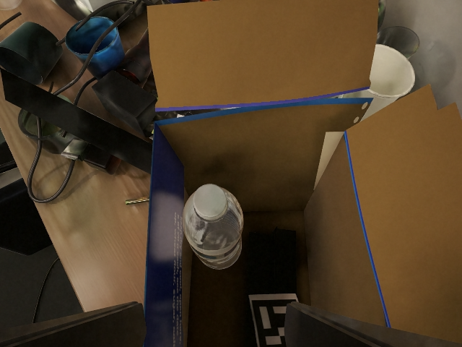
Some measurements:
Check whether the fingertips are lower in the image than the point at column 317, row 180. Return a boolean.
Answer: True
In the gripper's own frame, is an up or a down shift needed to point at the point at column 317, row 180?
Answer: down
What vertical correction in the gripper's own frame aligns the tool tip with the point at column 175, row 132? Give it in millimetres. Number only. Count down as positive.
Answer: 13
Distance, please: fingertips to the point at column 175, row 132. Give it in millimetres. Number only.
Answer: 209
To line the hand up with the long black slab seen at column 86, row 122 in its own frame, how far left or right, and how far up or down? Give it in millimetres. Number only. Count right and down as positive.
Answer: (-197, 53)
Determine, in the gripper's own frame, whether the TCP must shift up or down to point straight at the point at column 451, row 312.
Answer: down
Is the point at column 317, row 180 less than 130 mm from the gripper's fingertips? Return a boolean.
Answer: False
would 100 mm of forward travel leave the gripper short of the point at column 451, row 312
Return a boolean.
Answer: False
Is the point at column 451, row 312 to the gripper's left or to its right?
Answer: right
